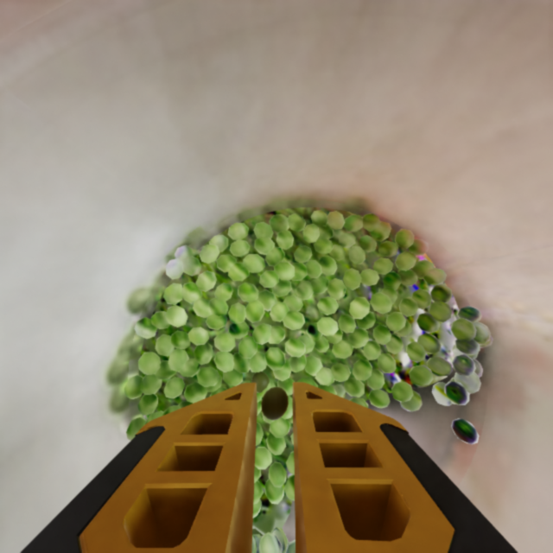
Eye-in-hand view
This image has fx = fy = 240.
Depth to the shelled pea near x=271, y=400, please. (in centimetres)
8.3 cm
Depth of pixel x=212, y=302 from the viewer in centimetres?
12.6 cm
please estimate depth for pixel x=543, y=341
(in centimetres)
11.3 cm
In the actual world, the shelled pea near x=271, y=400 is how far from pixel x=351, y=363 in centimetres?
6.9 cm
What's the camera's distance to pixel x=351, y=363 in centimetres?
13.6 cm
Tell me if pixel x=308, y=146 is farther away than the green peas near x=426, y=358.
no
